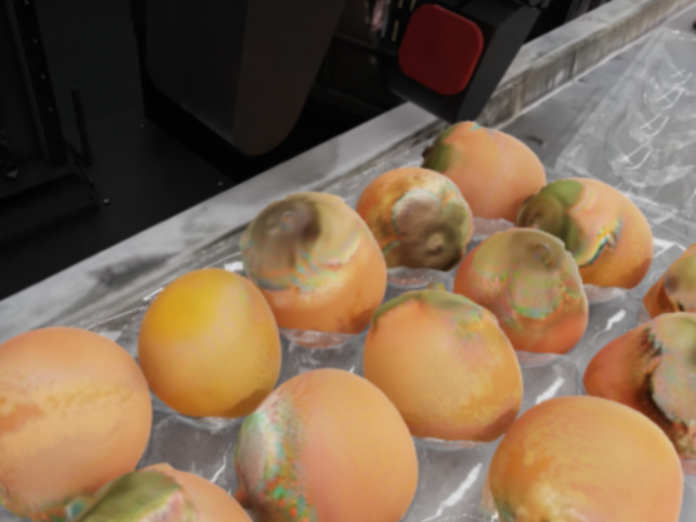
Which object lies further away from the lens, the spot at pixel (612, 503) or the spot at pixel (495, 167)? The spot at pixel (495, 167).
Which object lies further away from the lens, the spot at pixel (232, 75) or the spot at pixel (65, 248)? The spot at pixel (65, 248).
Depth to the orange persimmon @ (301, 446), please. About 4.8 inches.
